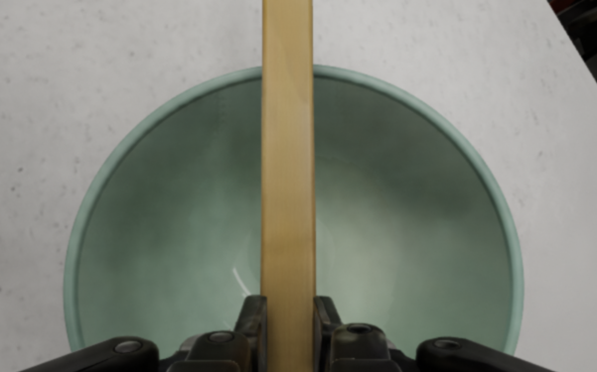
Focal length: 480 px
From the camera, how far is the point at [317, 44], in cm? Use a full sentence.
Answer:
The camera depth at the point at [317, 44] is 25.6 cm.
Estimate the camera's range to the point at [447, 311]. Measure in cm. Use a full sentence.
Answer:
The photo places the point at [447, 311] at a depth of 21.3 cm.
Give the 3D distance separating the point at [24, 81] and the point at [53, 73]. Measure in cm. Use a full sentence.
Answer:
The direct distance between the point at [24, 81] and the point at [53, 73] works out to 1.6 cm.
From the point at [447, 311], how far is the point at [394, 101], in cm? Use a full sentence.
Answer:
The distance of the point at [447, 311] from the point at [394, 101] is about 9.9 cm.
What is the depth value of the point at [397, 95], in cm? Use a full sentence.
Answer:
The camera depth at the point at [397, 95] is 17.0 cm.
Tell me the distance between the point at [31, 274] and the point at [317, 44]. Measure in cm. Use a full sentence.
Answer:
Taking depth into account, the point at [31, 274] and the point at [317, 44] are 19.6 cm apart.
